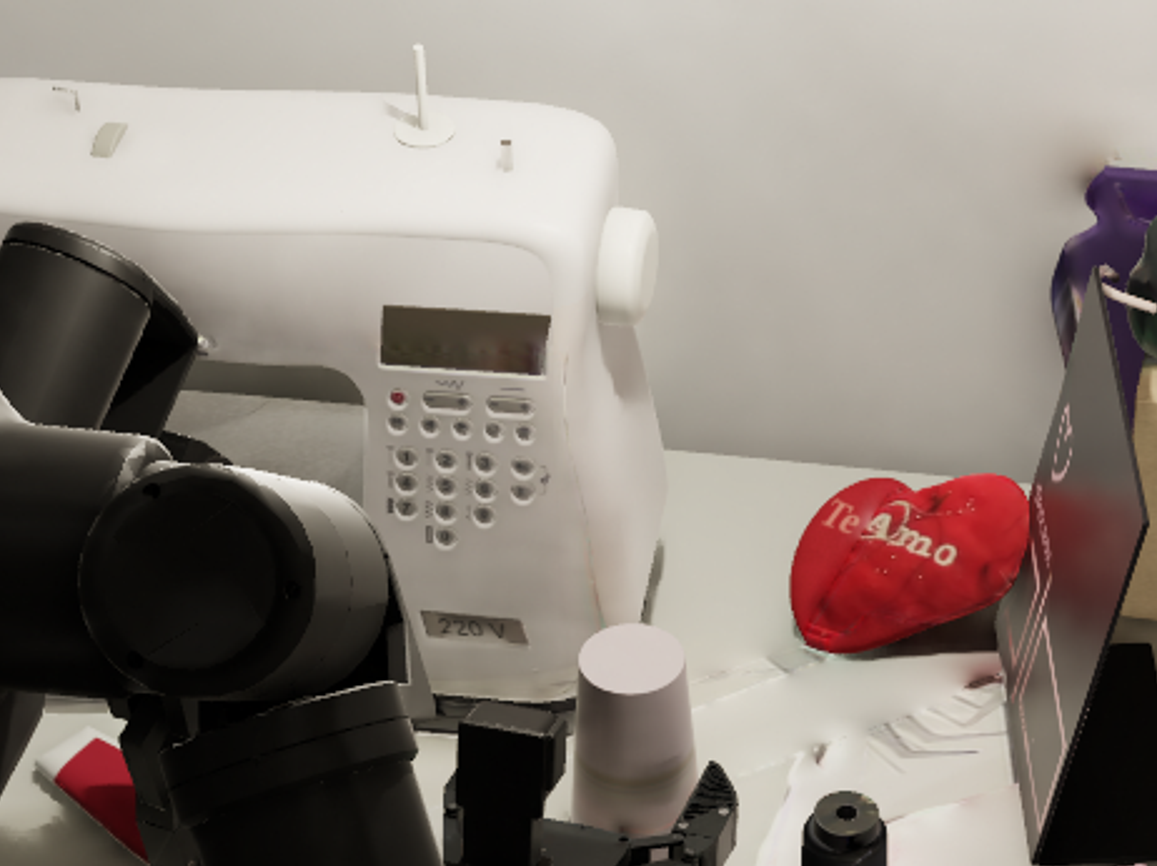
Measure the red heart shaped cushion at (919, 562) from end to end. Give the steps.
True size: about 13.2 cm
Edge pixels: (791, 568), (1021, 558)
Size in the image = sqrt((1021 - 791)^2 + (568 - 558)^2) = 230 px
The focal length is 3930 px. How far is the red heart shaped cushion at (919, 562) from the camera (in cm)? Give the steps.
Distance from the camera = focal length * true size / size in the image = 3930 * 13.2 / 230 = 225.5 cm
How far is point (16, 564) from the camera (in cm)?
142.8
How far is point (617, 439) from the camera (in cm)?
207.3
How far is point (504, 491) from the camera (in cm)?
203.7
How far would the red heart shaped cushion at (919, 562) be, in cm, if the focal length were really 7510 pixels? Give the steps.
Distance from the camera = focal length * true size / size in the image = 7510 * 13.2 / 230 = 431.0 cm
